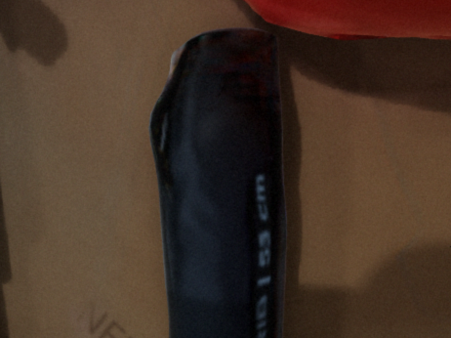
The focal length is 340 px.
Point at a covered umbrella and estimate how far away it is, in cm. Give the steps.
Pixel: (230, 312)
Edge pixels: (163, 256), (286, 250)
Apparent size = sqrt((286 - 163)^2 + (256 - 250)^2) = 123 px
Physical size ≈ 5.5 cm
Distance from the camera = focal length * physical size / apparent size = 340 * 5.5 / 123 = 15.2 cm
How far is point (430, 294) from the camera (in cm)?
16.5
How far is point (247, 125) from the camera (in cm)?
12.9
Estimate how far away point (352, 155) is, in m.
0.168
